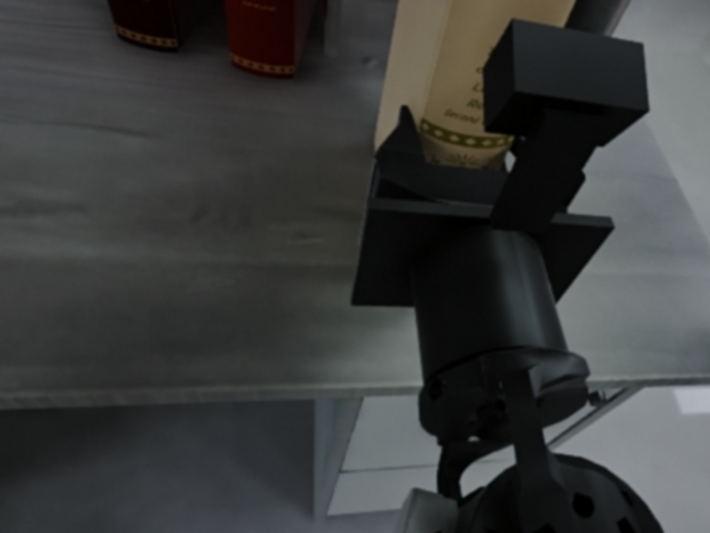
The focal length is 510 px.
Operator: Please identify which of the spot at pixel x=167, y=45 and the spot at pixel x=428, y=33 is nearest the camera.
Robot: The spot at pixel x=428, y=33
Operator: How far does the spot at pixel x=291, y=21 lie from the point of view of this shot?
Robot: 42.2 centimeters
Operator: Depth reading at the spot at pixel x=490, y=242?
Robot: 19.1 centimeters
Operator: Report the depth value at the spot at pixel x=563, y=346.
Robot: 17.3 centimeters
